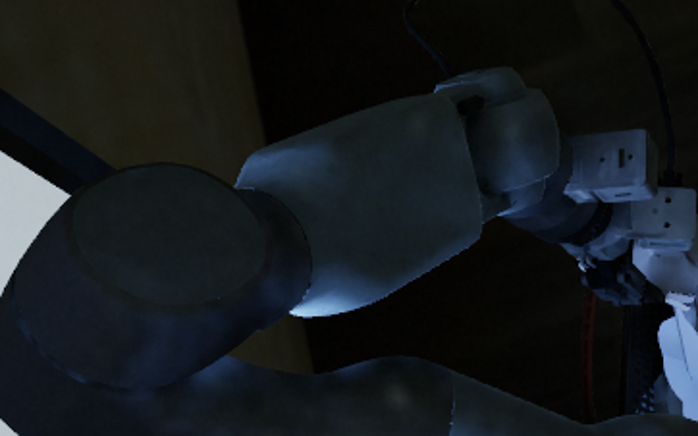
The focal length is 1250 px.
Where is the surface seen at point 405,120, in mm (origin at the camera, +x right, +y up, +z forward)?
(33, 56, 722)

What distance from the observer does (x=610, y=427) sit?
0.64 metres

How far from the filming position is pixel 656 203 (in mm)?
937

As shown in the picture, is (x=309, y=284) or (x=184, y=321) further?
(x=309, y=284)

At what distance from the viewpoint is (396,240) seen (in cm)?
69.8

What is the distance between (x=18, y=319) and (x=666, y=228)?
0.54 meters

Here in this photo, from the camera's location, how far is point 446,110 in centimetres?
75.3

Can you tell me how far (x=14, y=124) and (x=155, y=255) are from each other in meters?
0.62

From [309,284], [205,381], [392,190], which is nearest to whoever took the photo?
[205,381]

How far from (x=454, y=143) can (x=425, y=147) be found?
0.101 ft

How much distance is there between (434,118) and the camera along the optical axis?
2.434 ft

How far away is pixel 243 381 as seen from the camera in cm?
58.0

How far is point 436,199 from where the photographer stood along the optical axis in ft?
2.40

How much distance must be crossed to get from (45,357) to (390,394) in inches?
6.15

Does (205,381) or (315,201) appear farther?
(315,201)

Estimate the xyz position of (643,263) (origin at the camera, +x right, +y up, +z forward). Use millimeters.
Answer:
(254, -39, 1071)

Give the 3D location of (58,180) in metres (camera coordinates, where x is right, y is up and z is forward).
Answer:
(-0.270, 0.035, 1.189)

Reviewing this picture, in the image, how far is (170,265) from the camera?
1.753 ft

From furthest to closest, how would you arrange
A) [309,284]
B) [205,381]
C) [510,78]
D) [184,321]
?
[510,78] > [309,284] > [205,381] > [184,321]

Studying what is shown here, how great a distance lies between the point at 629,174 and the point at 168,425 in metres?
0.41

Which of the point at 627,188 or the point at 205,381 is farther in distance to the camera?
the point at 627,188

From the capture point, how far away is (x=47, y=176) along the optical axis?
117.9 centimetres
